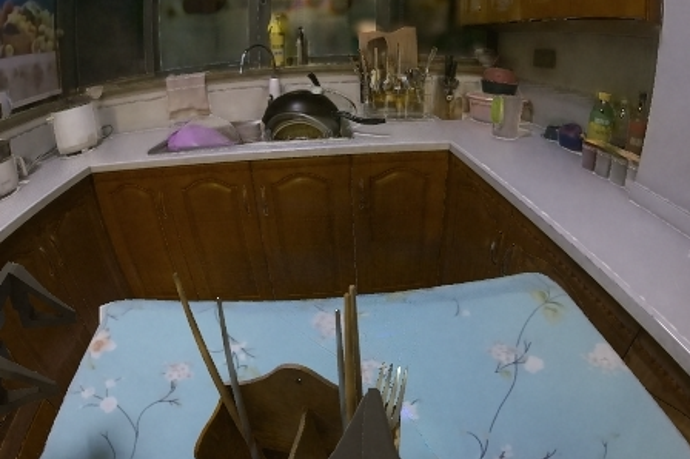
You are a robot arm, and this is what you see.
* **sideways move to the silver fork at 401,393:** Right 12 millimeters
* **horizontal and vertical gripper correction for pixel 157,385:** Left 307 millimeters / down 254 millimeters
* **fingers to the silver fork at 401,393 forward along the gripper's axis:** 89 millimeters
